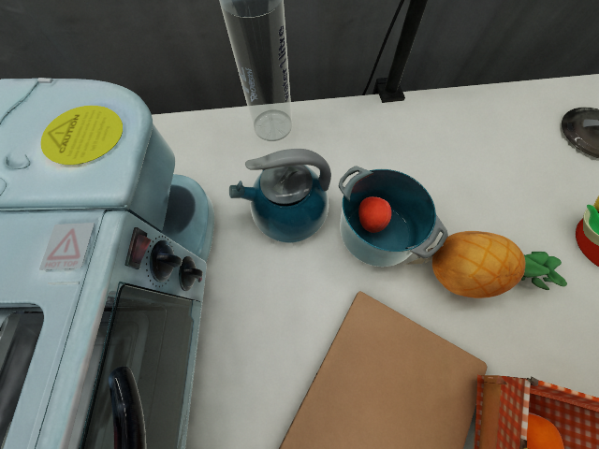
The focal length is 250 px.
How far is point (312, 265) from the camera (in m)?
0.378
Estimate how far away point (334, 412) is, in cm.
29.4
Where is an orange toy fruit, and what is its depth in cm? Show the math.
Pixel: (468, 259)
Edges: (485, 231), (485, 297)
Size in the image = 297 − 231 = 66 px
Actual size ≈ 7.9 cm
Distance = focal length × actual size ÷ size in the image = 250 × 7.9 ÷ 66 = 29.9 cm
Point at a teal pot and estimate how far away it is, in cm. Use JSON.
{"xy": [418, 214], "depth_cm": 35.9}
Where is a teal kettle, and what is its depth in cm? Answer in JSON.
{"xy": [286, 216], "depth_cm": 34.2}
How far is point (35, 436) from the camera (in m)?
0.139
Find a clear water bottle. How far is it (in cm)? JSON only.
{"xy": [256, 21], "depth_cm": 28.1}
